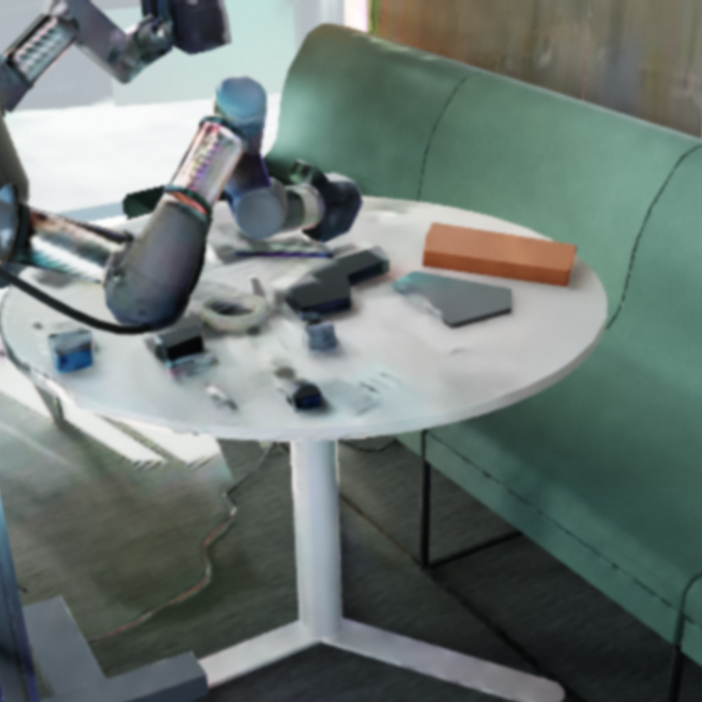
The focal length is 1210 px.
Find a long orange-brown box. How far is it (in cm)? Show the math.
Pixel: (478, 257)
Edges: (423, 243), (573, 265)
Apparent size = sqrt((573 - 423)**2 + (265 - 243)**2) = 152 px
Physical size ~ 27.3 cm
Distance = focal length * physical size / apparent size = 1210 * 27.3 / 152 = 217.3 cm
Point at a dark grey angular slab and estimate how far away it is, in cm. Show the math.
Pixel: (444, 292)
Edges: (398, 293), (511, 313)
Apparent size = sqrt((511 - 398)**2 + (313 - 293)**2) = 115 px
Physical size ~ 19.6 cm
Distance = focal length * physical size / apparent size = 1210 * 19.6 / 115 = 206.2 cm
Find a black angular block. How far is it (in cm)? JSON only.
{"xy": [319, 299], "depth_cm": 193.0}
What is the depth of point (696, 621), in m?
1.896
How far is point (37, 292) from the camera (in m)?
1.303
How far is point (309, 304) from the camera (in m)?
1.912
